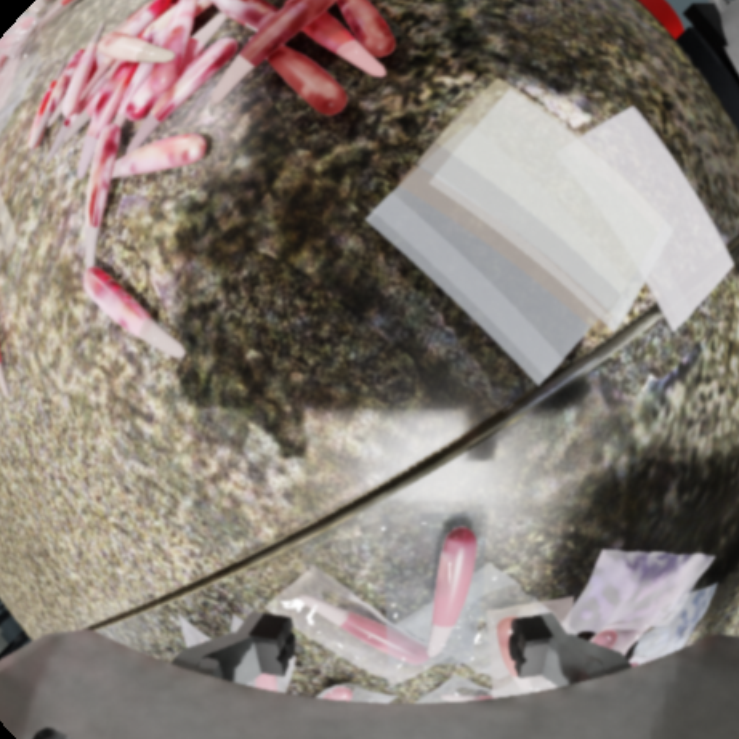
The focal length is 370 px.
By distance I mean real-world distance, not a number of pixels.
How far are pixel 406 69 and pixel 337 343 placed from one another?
0.521 feet

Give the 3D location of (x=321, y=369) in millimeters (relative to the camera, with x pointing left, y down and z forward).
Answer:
(24, 0, 183)

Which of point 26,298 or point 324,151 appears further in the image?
point 26,298

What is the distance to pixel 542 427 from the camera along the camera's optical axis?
17.3 centimetres

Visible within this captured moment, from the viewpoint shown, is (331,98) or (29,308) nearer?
(331,98)

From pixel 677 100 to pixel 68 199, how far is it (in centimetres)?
43.2

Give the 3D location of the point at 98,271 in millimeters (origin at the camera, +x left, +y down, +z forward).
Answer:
(170, -61, 180)

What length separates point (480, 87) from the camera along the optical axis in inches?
5.98

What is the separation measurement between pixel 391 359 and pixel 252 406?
79 millimetres

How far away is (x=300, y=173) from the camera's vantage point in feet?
0.558

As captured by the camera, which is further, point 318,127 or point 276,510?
point 276,510

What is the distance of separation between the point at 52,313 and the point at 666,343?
1.342ft

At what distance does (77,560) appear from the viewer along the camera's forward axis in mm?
237

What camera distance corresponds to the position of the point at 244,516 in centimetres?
20.2

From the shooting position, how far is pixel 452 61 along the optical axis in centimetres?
15.1

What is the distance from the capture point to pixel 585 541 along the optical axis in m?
0.180

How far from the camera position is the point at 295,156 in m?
0.169
